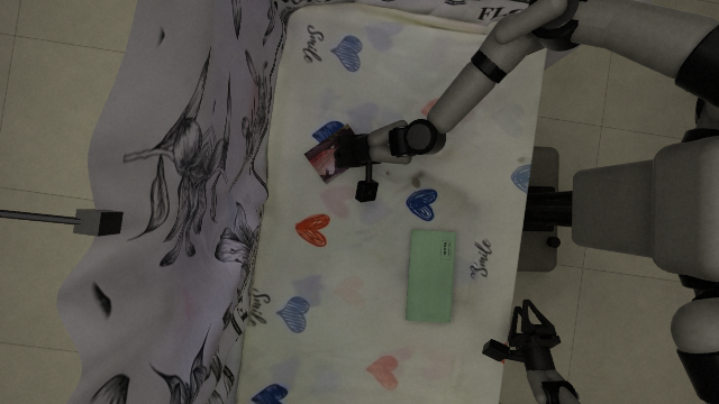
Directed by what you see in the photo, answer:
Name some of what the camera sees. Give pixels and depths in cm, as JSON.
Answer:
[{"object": "flat green rectangle", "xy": [427, 302], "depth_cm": 102.8}]

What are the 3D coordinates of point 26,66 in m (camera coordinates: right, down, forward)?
(-1.313, -0.534, 1.715)

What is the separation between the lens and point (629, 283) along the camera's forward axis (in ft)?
5.986

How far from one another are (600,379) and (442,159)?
1399 millimetres

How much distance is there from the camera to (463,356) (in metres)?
1.040

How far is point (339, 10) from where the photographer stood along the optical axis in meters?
1.026

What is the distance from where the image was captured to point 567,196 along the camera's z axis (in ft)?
3.932

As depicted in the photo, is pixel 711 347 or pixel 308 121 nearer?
pixel 711 347

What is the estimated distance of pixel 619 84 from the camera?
183.2 centimetres

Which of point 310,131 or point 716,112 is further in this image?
point 310,131

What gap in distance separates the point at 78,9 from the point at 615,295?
8.124 ft

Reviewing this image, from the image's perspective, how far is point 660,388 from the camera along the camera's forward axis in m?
1.826

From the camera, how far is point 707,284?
23.71 inches

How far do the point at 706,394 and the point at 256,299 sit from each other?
2.682ft

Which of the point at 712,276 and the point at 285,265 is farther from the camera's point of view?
the point at 285,265

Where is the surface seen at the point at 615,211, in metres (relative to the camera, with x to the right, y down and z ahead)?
(0.478, 0.018, 0.813)

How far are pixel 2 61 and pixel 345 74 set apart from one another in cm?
154.8

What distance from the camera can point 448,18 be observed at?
102.0cm
